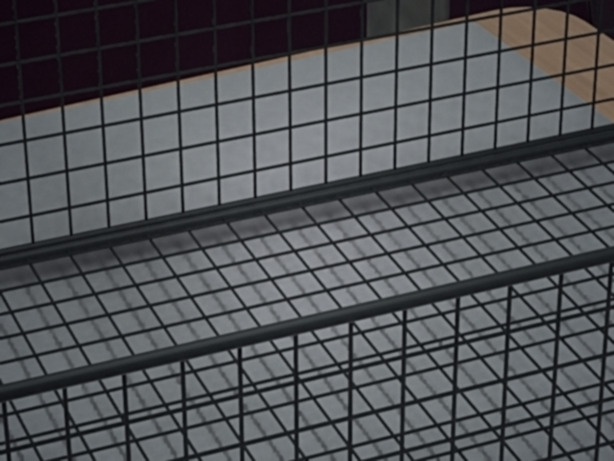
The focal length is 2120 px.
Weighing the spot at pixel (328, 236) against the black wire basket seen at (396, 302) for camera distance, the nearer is the black wire basket seen at (396, 302).
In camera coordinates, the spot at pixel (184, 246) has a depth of 67.8 cm.
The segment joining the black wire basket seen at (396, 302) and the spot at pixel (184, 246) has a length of 22.2 cm.
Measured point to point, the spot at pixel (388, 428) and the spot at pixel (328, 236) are 10.5 cm apart.
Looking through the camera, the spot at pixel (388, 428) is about 57.4 cm away.
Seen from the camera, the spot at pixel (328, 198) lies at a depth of 68.8 cm.
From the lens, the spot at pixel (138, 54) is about 64.3 cm away.
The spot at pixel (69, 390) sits 60.7 cm from the camera.
